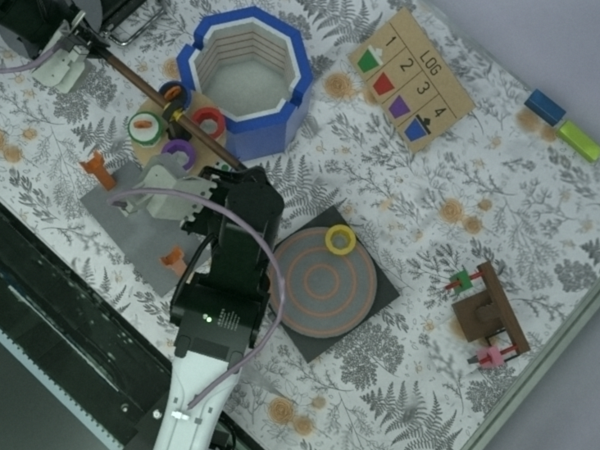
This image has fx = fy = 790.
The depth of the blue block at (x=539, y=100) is 1.27 meters.
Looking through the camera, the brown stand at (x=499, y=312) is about 1.09 meters away.
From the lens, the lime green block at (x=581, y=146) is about 1.27 meters away.
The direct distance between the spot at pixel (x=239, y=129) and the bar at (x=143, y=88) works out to 0.18 meters.
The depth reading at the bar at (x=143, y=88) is 0.98 meters.
